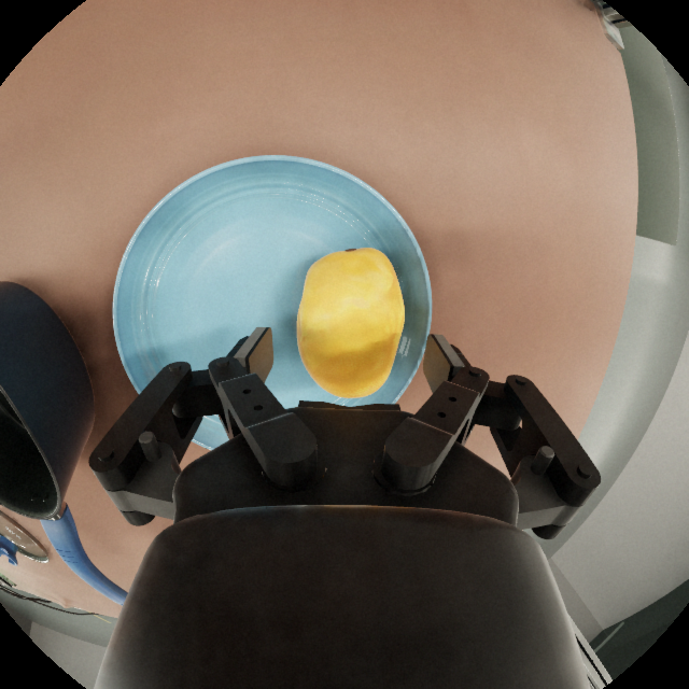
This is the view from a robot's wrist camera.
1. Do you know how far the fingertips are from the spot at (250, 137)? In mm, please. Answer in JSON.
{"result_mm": 136}
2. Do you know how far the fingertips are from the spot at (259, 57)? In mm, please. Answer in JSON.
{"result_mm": 188}
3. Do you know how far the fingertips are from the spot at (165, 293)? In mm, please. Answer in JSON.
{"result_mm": 119}
